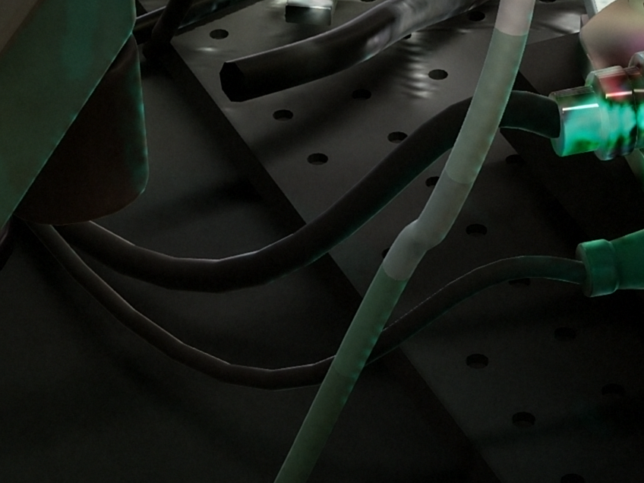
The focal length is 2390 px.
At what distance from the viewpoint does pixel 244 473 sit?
1.963ft

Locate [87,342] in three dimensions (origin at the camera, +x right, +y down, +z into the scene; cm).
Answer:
(-6.3, 2.7, 64.1)

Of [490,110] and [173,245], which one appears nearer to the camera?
[490,110]

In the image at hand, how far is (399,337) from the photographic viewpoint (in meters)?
0.546

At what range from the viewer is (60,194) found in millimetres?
354

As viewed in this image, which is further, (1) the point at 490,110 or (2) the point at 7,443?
(2) the point at 7,443

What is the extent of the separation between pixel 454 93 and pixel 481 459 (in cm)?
16.2

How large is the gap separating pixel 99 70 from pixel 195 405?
0.950 ft

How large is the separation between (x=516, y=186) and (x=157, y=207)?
0.104 metres

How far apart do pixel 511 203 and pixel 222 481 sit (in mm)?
126

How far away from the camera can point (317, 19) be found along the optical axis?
2.378ft

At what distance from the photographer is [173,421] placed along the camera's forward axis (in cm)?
61.5

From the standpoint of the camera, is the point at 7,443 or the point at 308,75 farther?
the point at 308,75

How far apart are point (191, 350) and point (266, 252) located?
3.1cm

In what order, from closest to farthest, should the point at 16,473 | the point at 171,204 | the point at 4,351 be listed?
1. the point at 16,473
2. the point at 4,351
3. the point at 171,204

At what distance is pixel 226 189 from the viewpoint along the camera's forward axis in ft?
2.287

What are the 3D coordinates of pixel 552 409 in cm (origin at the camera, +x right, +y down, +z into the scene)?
(5.8, 4.2, 59.6)

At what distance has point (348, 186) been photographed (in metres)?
0.675

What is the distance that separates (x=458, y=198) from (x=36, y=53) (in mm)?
173

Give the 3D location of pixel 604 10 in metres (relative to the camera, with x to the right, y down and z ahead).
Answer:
(0.077, -0.063, 0.650)

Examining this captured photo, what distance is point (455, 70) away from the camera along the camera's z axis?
0.723 m

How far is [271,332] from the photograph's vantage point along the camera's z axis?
643 mm

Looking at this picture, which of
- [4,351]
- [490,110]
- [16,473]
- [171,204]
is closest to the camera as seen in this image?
[490,110]
